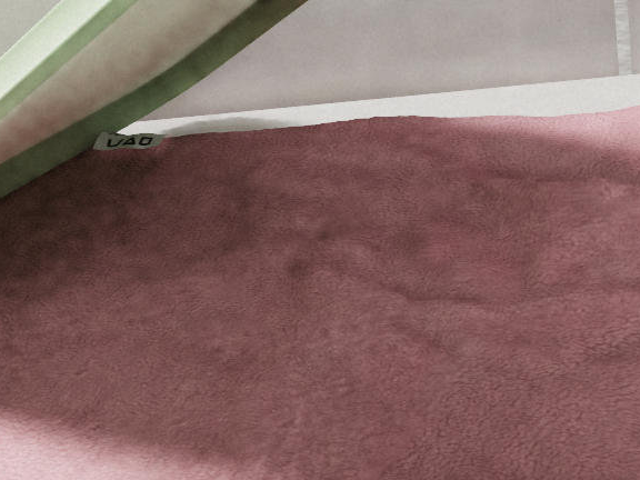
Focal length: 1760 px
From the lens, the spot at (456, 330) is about 63 cm away.
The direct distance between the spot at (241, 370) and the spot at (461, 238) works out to 12 cm.
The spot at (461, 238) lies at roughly 70 cm from the camera.
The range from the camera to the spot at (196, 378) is 63 cm.
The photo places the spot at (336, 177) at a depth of 76 cm.
